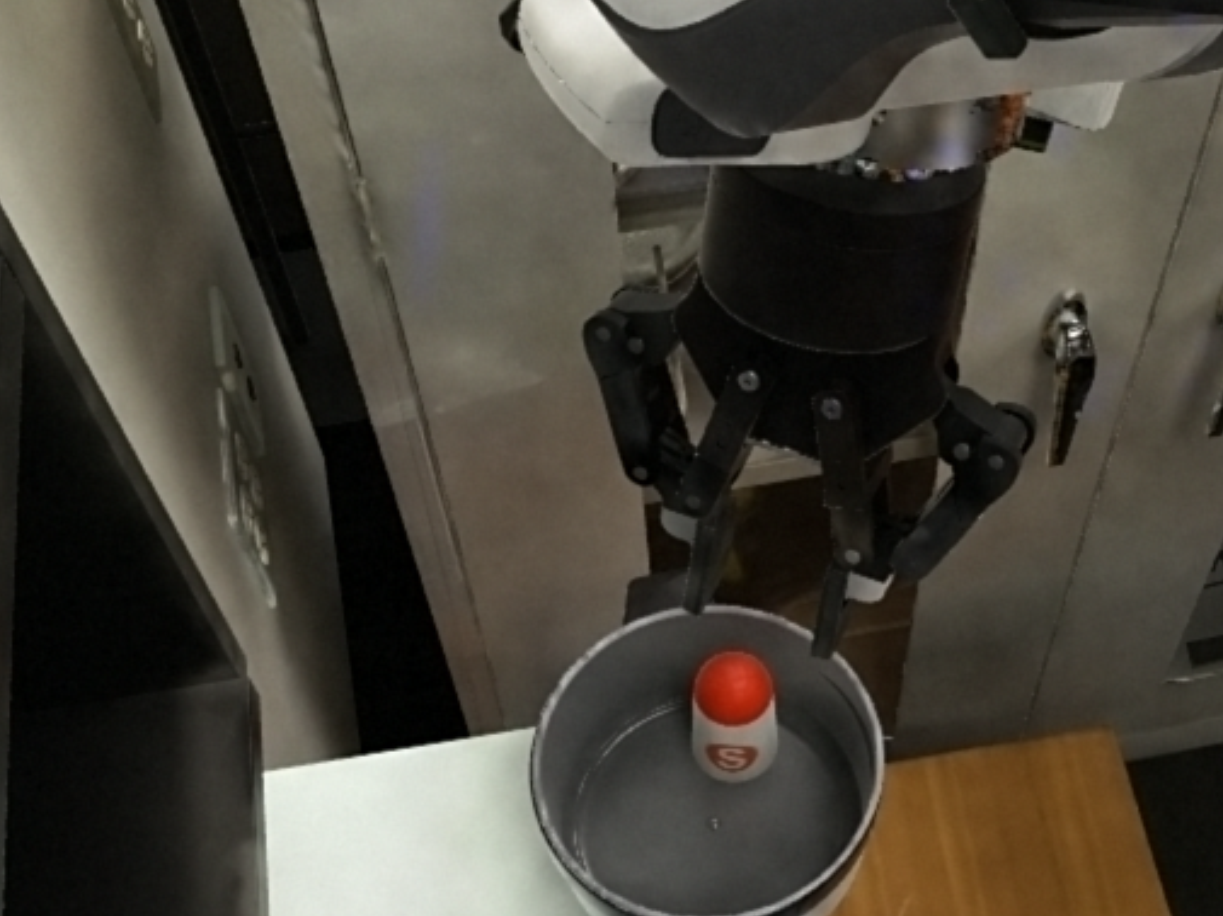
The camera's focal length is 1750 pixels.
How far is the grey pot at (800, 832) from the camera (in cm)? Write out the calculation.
Physical size ≈ 12.7 cm
Opposite edges: (547, 699), (859, 861)
Size in the image = sqrt((859 - 547)^2 + (861 - 699)^2) = 352 px
Depth = focal length * physical size / size in the image = 1750 * 12.7 / 352 = 63.1 cm
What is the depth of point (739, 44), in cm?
28.9
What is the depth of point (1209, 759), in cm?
163.7
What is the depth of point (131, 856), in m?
0.448
